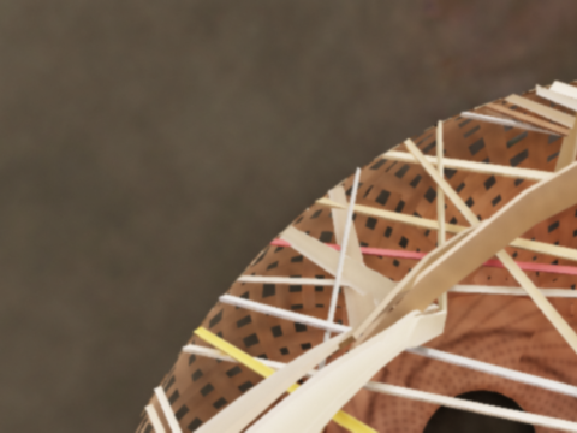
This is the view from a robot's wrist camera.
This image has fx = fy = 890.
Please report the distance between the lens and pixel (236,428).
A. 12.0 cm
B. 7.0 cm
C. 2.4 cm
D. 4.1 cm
B.

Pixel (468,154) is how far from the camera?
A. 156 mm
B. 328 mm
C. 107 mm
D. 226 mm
D.

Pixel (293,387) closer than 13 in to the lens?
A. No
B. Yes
B.

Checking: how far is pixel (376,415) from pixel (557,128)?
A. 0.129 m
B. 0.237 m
A.

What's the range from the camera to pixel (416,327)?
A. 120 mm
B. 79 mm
A.

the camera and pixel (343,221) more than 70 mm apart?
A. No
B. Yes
B.

